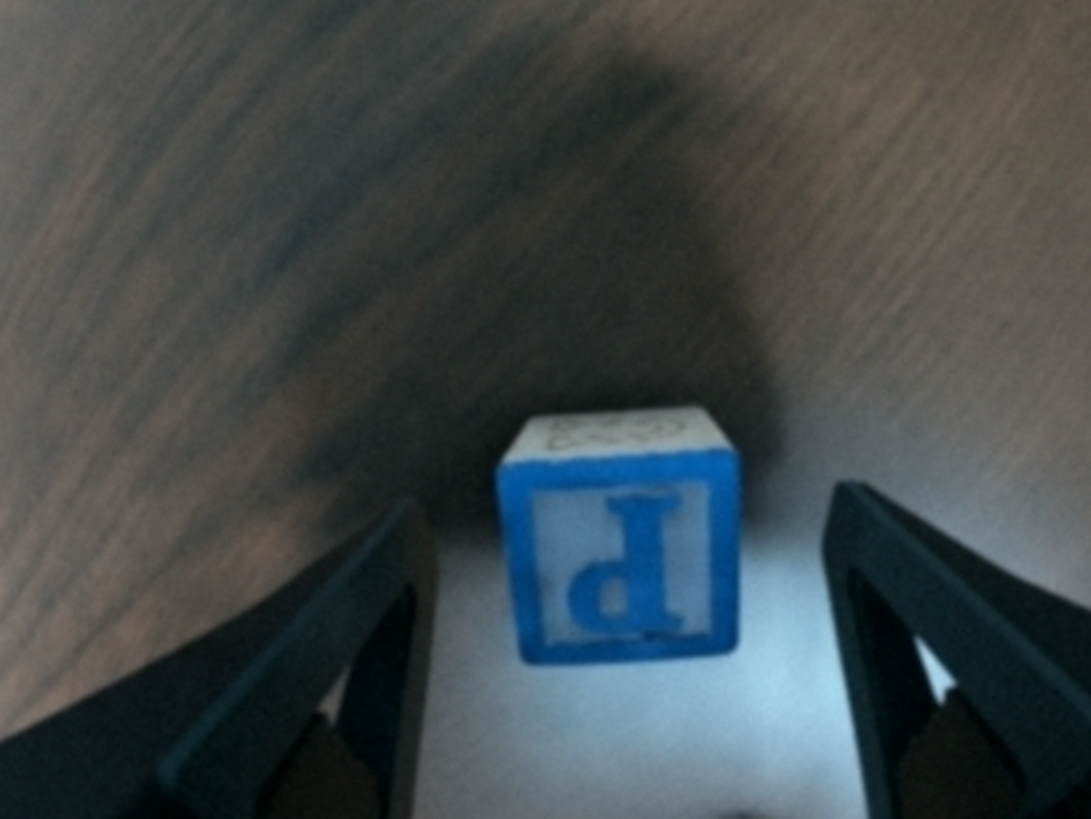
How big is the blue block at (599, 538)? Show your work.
Physical span: about 3.0 cm
Opposite edges: (505, 545), (740, 530)
Apparent span = sqrt((740 - 505)^2 + (545 - 530)^2) = 235 px
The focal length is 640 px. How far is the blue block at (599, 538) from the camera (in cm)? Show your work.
Depth = focal length * physical span / apparent span = 640 * 3.0 / 235 = 8.2 cm
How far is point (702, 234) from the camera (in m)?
0.10
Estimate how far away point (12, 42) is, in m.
0.10
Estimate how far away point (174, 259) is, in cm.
10.7
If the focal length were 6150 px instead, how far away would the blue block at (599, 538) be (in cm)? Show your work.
Depth = focal length * physical span / apparent span = 6150 * 3.0 / 235 = 78.5 cm
